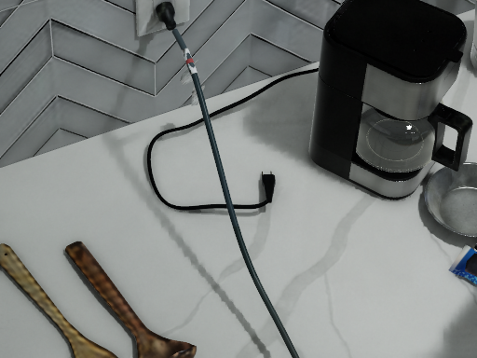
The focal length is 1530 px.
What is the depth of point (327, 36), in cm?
199.8
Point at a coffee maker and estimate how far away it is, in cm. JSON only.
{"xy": [362, 38], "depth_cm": 199.3}
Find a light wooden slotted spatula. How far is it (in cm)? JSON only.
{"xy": [44, 303], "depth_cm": 201.0}
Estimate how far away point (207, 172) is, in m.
2.17
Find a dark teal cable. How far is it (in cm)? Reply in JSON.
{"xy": [214, 148], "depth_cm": 198.8}
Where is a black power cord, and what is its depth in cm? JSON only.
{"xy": [156, 192], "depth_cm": 213.7}
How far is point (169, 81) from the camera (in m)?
2.19
